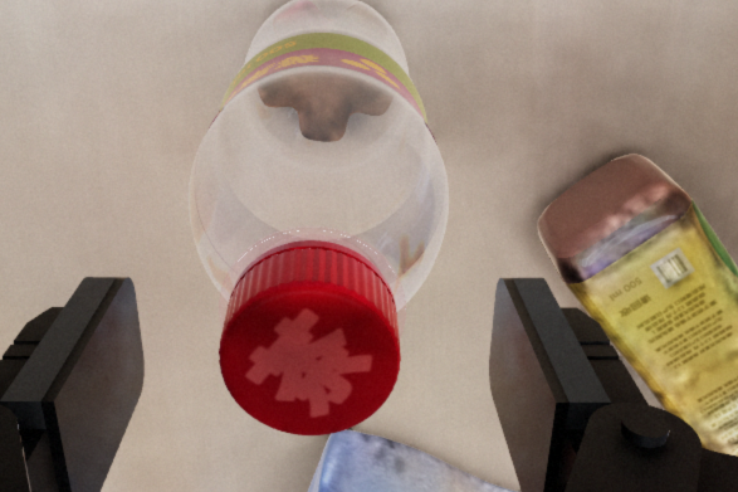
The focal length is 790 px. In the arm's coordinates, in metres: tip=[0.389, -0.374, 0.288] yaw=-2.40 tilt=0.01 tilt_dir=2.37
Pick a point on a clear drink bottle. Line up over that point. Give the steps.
Clear drink bottle: pixel (302, 108)
Going straight down, the gripper lands at: (331, 63)
Offset right in the picture ≈ -0.004 m
Offset up in the picture ≈ 0.025 m (measured in the arm's xy plane; from this camera angle, the point appears below the landing spot)
Picture right, in the arm's axes = (cos(yaw), sin(yaw)) = (cos(-2.40), sin(-2.40)) = (-0.737, -0.675)
Picture up, in the arm's axes = (-sin(yaw), cos(yaw)) = (0.675, -0.737)
Move = offset right · picture right + offset up · picture up = -0.004 · (-0.737, -0.675) + 0.025 · (0.675, -0.737) = (0.020, -0.016) m
Target = tip + move = (0.389, -0.374) + (0.020, -0.016) = (0.409, -0.390) m
Distance to move = √(0.020² + (-0.016)²) = 0.026 m
Lined up before moving (within 0.02 m)? 0.026 ≥ 0.02, so no
